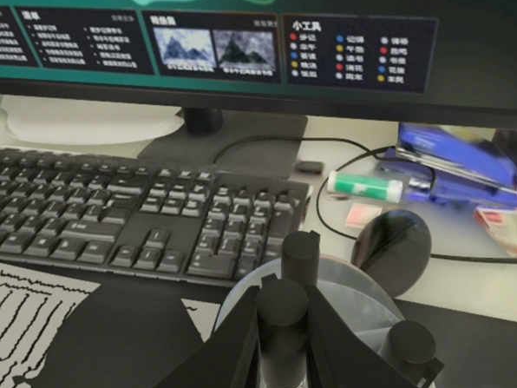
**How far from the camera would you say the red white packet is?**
I'd estimate 31.3 cm.

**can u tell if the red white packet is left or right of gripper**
Right.

